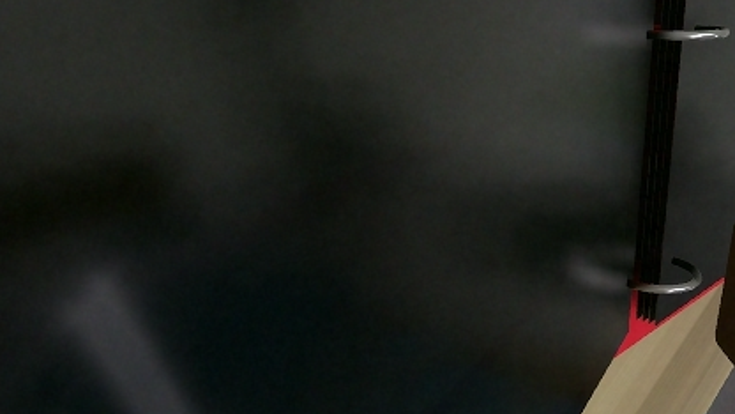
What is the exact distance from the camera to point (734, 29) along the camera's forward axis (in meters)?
0.24

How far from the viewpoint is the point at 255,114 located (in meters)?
0.07

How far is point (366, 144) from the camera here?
3.30 inches

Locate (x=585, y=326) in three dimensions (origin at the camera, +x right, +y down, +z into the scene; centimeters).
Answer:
(6.0, 3.2, 18.8)

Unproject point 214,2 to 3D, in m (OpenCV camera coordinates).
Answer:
(-0.013, -0.018, 0.060)

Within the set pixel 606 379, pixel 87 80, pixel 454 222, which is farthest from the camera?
pixel 606 379

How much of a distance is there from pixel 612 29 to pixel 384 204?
0.11 metres

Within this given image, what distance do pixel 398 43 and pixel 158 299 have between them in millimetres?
45

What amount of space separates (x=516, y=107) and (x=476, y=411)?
56mm

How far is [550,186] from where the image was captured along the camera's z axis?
14.6cm

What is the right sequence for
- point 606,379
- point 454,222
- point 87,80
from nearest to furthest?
1. point 87,80
2. point 454,222
3. point 606,379

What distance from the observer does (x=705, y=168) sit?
247mm

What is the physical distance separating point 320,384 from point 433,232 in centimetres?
3.0

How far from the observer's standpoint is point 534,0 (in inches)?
4.85

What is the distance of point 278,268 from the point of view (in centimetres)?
7.3

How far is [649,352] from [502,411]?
18.0 cm

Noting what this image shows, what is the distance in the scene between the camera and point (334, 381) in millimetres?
86

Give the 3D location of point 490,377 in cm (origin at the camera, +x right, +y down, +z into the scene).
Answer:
(2.3, 3.2, 13.2)

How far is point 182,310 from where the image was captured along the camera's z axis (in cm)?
6.3

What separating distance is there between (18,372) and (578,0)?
129 millimetres

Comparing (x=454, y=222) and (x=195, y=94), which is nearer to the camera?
(x=195, y=94)

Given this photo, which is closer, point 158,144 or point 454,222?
point 158,144
